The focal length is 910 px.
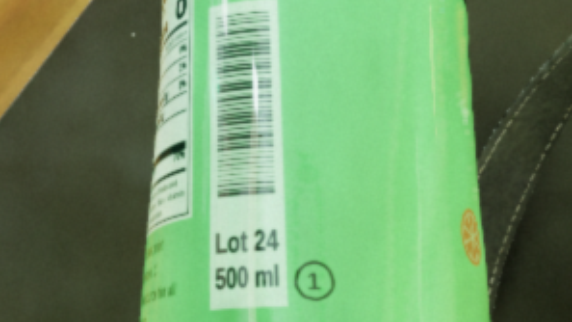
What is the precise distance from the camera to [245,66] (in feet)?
0.524

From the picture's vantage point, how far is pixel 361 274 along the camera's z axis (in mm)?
148

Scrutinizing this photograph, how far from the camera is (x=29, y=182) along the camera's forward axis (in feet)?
1.321

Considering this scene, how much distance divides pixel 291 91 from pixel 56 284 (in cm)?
26.5

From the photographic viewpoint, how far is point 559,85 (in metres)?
0.388

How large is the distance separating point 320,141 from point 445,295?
3.4cm

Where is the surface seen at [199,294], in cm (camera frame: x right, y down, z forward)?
(-1.4, 2.2, 15.1)

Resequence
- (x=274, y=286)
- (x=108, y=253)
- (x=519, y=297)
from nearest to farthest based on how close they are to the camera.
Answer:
(x=274, y=286)
(x=108, y=253)
(x=519, y=297)

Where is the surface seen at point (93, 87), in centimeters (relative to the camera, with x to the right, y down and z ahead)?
(-8.8, -3.3, 41.8)

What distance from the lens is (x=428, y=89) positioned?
16.3 centimetres

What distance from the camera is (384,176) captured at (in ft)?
0.507

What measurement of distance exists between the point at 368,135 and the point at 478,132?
0.305m

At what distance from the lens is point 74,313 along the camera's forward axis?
1.288 feet

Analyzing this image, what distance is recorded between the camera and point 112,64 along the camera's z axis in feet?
1.387

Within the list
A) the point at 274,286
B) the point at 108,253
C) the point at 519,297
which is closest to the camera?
the point at 274,286

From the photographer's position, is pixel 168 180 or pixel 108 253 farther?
pixel 108 253

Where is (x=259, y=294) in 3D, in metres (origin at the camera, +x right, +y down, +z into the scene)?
(-0.004, 0.022, 0.147)

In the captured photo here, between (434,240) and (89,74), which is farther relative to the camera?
(89,74)

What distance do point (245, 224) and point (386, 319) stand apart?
28mm

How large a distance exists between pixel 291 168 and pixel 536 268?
31.4 centimetres

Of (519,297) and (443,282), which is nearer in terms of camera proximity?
(443,282)

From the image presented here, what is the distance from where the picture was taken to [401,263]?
150mm

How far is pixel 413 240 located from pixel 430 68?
33 mm
